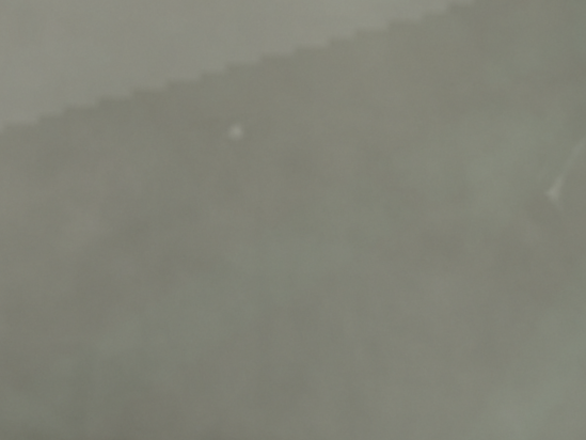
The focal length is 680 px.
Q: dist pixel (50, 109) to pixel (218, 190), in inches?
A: 1.5 in
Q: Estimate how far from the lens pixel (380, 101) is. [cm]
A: 13.2 cm
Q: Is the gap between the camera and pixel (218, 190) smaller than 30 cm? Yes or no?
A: Yes
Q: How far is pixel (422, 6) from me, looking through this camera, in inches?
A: 5.4 in
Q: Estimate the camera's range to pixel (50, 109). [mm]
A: 136 mm
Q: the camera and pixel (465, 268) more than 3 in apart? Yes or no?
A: Yes
